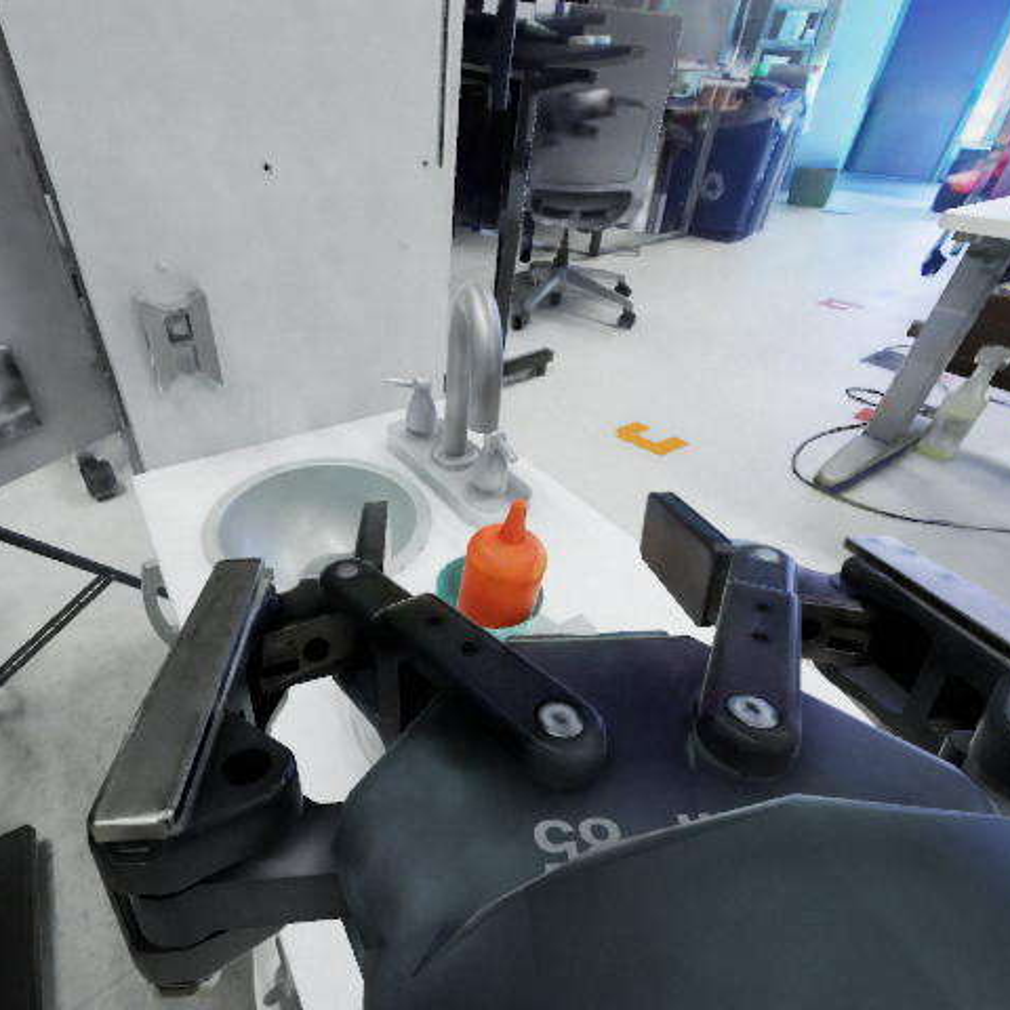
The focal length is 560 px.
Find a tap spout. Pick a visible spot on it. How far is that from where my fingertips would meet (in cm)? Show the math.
Where the fingertips would meet: at (510, 513), depth ≈ 17.3 cm
Tap spout: at (466, 337), depth ≈ 39.3 cm
Ahead = object depth - fingertip depth = 39.3 - 17.3 = 22.0 cm
Right of the fingertips ≈ 0.0 cm
Down from the fingertips ≈ -12.0 cm
Total distance = √(ahead² + right² + down²) = √(22.0² + 0.0² + (-12.0)²) = 25.1 cm
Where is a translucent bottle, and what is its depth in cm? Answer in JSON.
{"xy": [971, 398], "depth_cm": 133.3}
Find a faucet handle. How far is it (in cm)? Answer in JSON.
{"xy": [426, 415], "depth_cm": 47.4}
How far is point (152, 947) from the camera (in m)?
0.069
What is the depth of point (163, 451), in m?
0.459
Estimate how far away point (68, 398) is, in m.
0.606
